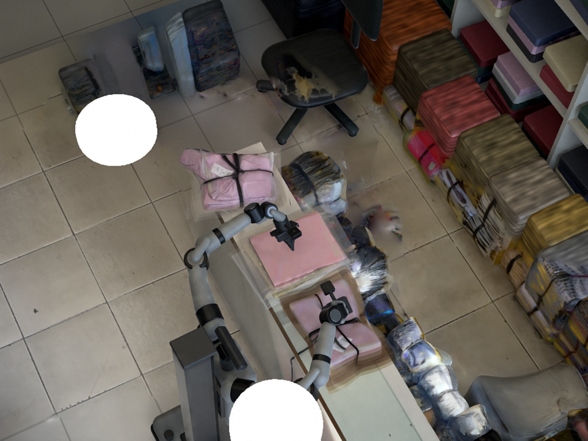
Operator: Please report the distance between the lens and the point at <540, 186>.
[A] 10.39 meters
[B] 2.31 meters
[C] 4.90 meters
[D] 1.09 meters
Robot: C
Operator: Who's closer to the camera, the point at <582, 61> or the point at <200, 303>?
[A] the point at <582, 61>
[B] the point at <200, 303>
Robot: B
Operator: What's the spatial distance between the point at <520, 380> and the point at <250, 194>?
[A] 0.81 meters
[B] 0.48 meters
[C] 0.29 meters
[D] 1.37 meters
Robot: D
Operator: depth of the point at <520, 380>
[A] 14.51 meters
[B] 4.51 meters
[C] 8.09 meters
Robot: B
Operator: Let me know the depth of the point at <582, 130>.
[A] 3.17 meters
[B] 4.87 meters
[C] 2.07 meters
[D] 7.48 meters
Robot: B
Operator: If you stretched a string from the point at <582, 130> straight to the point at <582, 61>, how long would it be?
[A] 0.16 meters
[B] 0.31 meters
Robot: B
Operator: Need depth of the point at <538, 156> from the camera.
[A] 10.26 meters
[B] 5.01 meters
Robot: B
